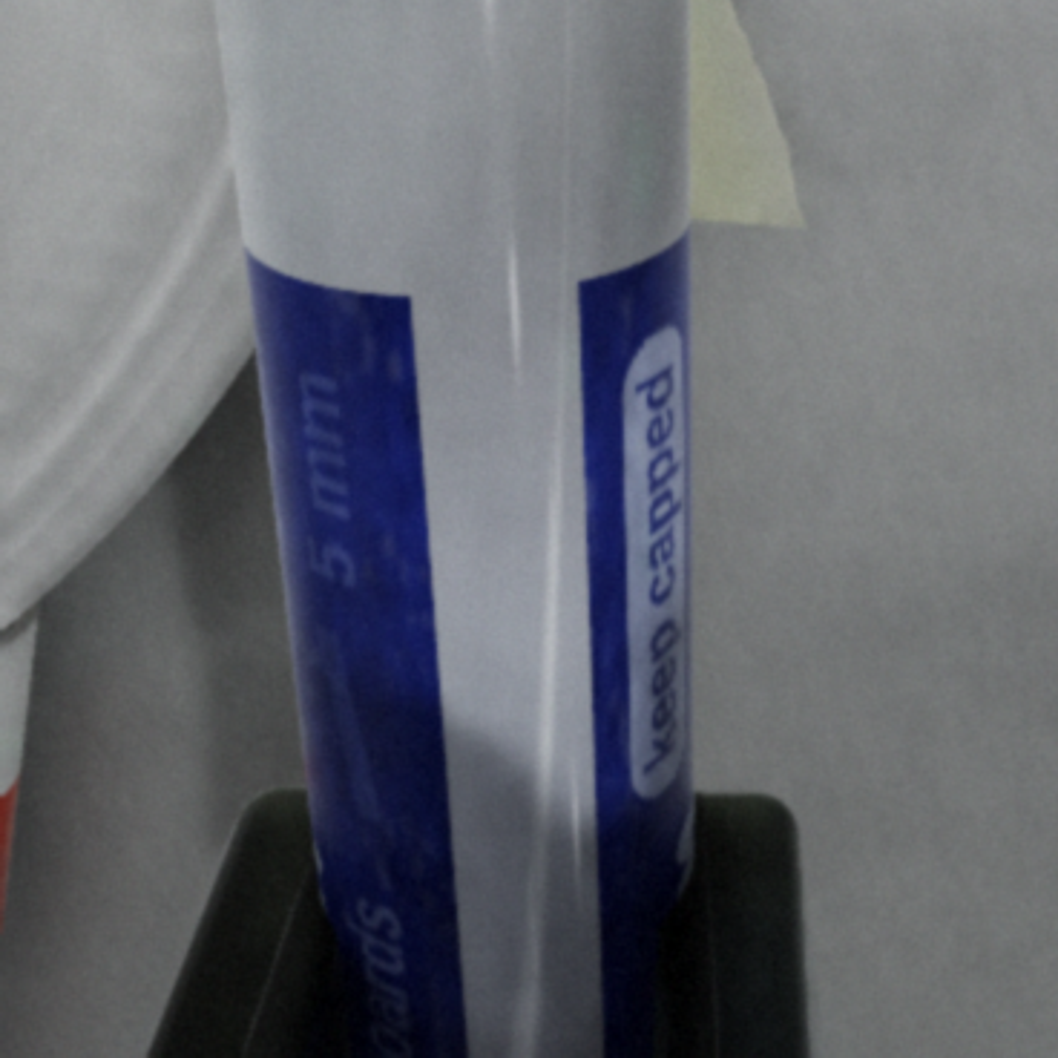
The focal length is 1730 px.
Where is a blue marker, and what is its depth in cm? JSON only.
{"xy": [493, 464], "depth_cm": 6.4}
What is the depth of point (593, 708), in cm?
7.0
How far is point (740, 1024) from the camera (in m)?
0.072
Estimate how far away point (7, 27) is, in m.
0.128
